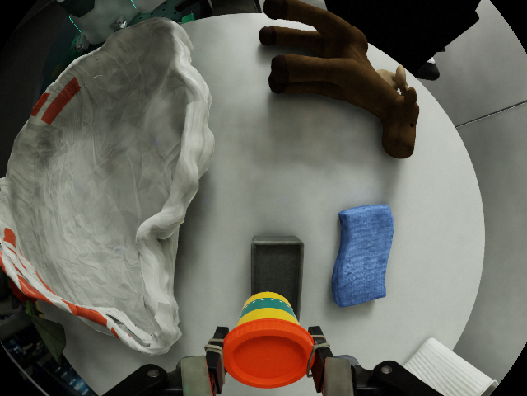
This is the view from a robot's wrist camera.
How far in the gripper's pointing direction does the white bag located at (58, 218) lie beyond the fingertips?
9.7 cm.
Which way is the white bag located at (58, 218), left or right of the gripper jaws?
Left.
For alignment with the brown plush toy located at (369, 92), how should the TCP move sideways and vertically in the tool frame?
10.4 cm to the right and 19.4 cm up.
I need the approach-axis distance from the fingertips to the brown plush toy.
6.1 cm.
